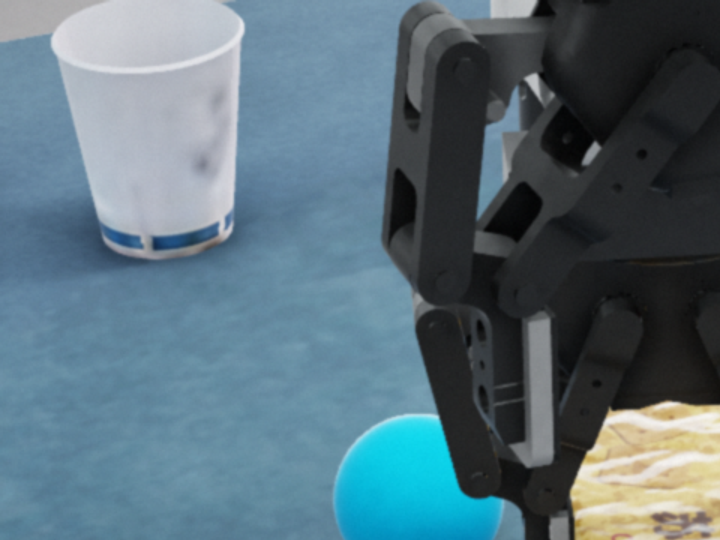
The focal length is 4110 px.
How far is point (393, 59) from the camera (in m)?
1.923
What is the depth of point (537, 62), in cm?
86.0
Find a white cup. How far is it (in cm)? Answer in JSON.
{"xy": [159, 93], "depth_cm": 169.9}
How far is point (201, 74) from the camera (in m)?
1.703
